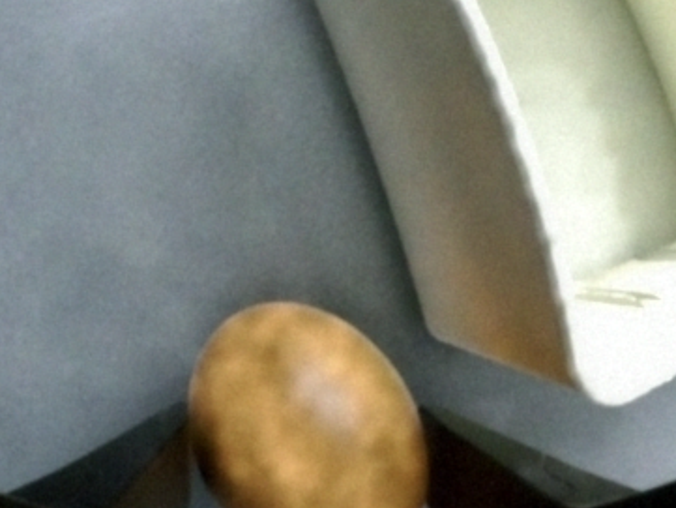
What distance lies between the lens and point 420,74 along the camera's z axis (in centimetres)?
8.4

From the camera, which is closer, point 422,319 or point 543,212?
point 543,212

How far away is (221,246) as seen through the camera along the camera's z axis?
0.12 metres

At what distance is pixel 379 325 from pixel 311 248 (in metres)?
0.03

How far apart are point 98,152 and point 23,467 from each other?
0.287 ft

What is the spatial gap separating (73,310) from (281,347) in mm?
67

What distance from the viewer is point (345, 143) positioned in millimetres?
130

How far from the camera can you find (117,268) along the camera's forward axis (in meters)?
0.12

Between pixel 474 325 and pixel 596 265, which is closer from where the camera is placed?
pixel 474 325

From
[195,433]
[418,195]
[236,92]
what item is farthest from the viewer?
[236,92]

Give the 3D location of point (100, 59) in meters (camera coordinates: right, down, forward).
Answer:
(-0.061, -0.053, 0.121)

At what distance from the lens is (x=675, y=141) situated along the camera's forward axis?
0.15 metres

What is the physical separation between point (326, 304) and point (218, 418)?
53 millimetres

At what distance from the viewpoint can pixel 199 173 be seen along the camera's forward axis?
0.408 ft

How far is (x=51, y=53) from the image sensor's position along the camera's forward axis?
0.12m

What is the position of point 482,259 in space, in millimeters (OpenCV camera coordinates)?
(24, 1, 85)

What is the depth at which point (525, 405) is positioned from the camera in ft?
0.45
